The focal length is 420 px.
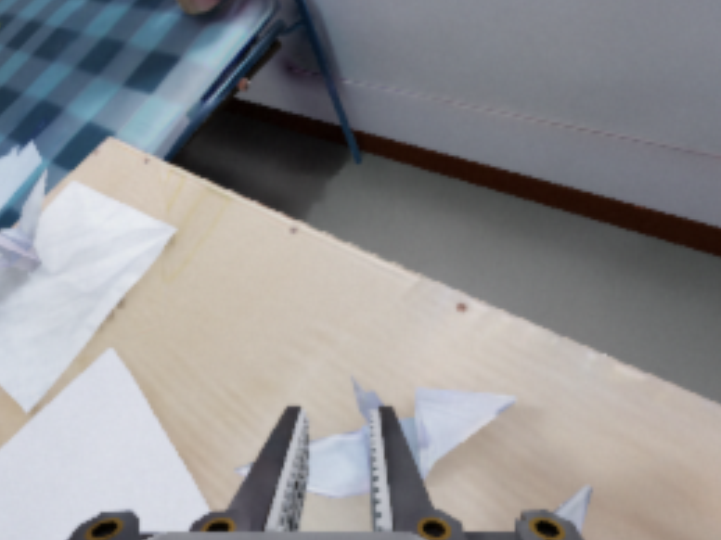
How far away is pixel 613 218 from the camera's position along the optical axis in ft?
3.374

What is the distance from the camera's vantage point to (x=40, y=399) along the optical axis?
0.391 metres

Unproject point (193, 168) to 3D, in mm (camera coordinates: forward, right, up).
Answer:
(1577, -636, 400)

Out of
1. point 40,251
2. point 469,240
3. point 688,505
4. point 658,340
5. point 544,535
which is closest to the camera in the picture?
point 544,535

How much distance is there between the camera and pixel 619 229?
1.042 m

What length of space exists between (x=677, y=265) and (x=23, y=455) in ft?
3.865

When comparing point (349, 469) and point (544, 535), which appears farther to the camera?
point (349, 469)

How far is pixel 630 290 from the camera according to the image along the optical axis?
0.969 metres

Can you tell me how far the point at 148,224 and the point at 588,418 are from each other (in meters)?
0.447

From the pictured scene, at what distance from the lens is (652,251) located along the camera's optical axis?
3.270ft

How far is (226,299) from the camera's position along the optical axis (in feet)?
1.284

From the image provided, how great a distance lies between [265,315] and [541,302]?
813 mm

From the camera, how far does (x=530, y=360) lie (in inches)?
11.84

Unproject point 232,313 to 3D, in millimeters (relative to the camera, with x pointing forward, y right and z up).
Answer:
(383, -115, -35)

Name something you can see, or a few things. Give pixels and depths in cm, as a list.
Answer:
- white paper square [87, 235]: 48.3 cm
- origami crane [446, 410]: 24.0 cm

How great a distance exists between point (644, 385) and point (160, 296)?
1.316ft

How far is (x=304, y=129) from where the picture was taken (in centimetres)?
147.9

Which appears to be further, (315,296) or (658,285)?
(658,285)
